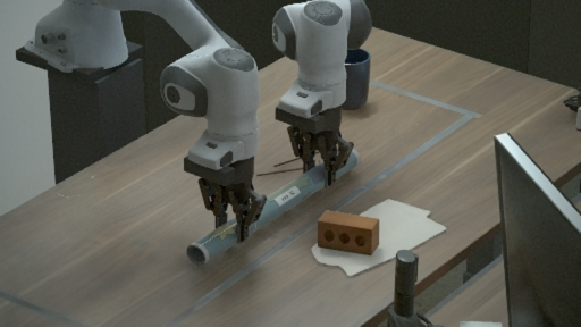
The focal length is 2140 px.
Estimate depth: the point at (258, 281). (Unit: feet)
The point at (258, 281) sits about 12.0 feet away.
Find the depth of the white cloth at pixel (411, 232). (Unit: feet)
Estimated at 12.4 feet.
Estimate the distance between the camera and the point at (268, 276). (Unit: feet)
It's 12.0 feet away.
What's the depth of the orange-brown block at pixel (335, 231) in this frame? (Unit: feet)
12.2 feet from the camera.
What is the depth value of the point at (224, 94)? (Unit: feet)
Depth: 11.7 feet.
